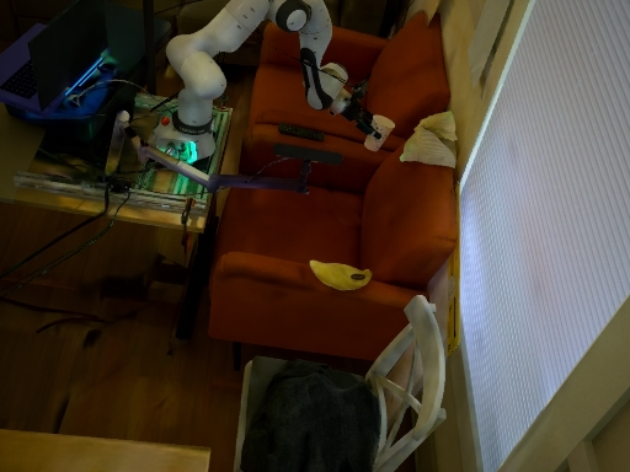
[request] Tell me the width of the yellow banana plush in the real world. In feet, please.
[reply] around 0.3 feet
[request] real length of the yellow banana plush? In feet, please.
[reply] around 0.6 feet
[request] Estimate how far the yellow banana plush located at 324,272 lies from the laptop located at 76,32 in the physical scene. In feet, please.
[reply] around 3.6 feet
